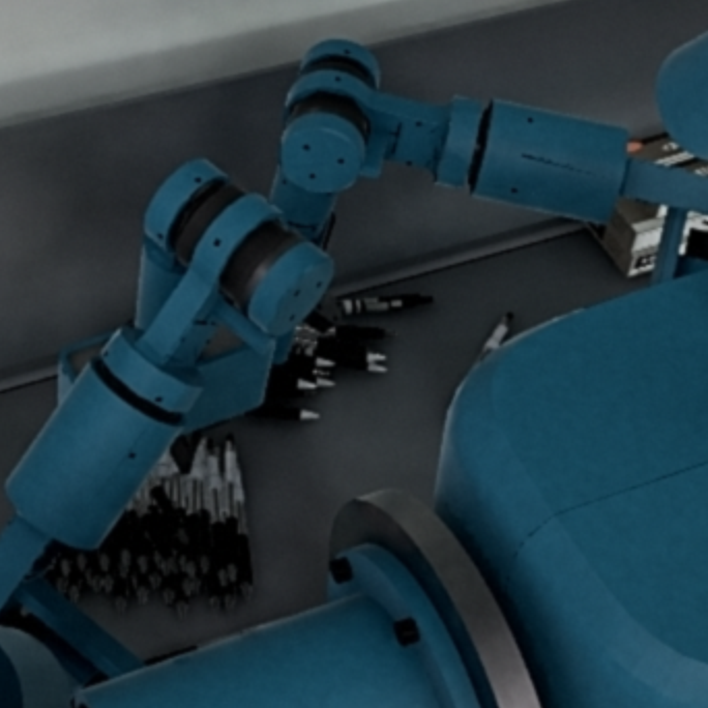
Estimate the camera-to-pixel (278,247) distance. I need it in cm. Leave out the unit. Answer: 91
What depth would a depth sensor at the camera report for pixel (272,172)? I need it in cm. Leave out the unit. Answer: 136
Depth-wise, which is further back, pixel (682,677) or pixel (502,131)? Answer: pixel (502,131)
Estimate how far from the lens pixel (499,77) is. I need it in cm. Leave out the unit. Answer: 139
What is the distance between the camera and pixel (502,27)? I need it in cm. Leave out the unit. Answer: 135
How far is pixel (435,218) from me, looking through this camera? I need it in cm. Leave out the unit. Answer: 149
